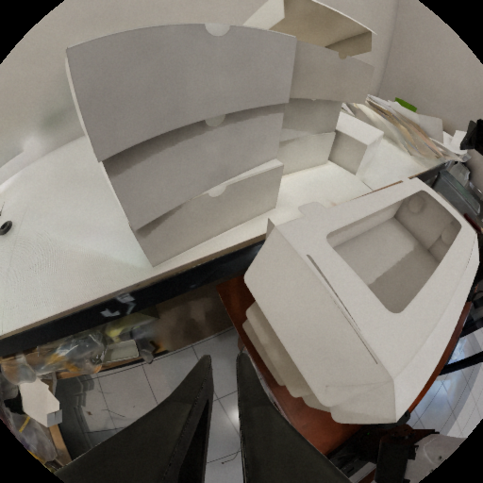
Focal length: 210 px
point [312, 274] left or right of hand: right
left-right and up-down from the gripper's centerline to the white window box at [348, 330]: right: 6.3 centimeters / up: 0.3 centimeters
finger-to-point [361, 295] gap: 8.0 centimeters
measured fingertip distance to point [305, 131]: 28.0 centimeters
the white window box at [348, 330] ahead of fingertips along the tool axis: 1.3 centimeters
